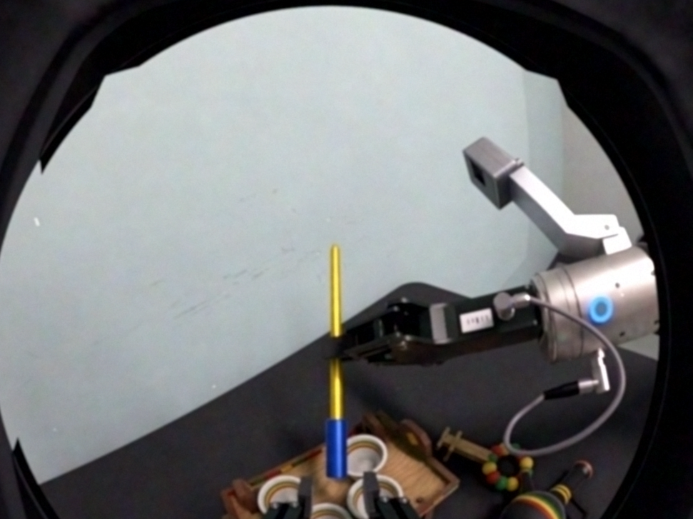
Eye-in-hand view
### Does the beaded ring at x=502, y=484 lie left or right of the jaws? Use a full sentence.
To line up with the beaded ring, the gripper must shift right.

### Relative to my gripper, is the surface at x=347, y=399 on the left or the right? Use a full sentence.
The surface at x=347, y=399 lies to the gripper's right.

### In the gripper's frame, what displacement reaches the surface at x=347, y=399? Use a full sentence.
Measured from the fingertips in the end effector's frame, the surface at x=347, y=399 lies 20 millimetres right, 61 millimetres down and 284 millimetres forward.

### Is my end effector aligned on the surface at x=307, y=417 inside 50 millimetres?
No.

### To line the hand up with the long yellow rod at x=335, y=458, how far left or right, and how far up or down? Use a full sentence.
The end effector points straight at the long yellow rod at x=335, y=458 after shifting 1 millimetre left and 6 millimetres up.

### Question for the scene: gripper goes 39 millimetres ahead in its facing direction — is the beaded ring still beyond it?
Yes.

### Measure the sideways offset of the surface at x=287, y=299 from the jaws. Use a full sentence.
I need to move sideways to line up with the surface at x=287, y=299, and the move is 80 millimetres left.

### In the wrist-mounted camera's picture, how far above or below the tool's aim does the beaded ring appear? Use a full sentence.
In the tool frame, the beaded ring's up/down displacement from the approach line is 102 millimetres down.

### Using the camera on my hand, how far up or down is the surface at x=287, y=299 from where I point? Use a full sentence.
The up/down offset of the surface at x=287, y=299 from the tool axis, in the gripper's frame, is 79 millimetres up.

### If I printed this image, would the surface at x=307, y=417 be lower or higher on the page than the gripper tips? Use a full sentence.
The surface at x=307, y=417 is higher in the image.

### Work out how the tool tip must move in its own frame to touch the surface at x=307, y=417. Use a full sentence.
In the gripper's own frame, the offset from the fingertips to the surface at x=307, y=417 is 38 millimetres left, 83 millimetres down and 263 millimetres forward.

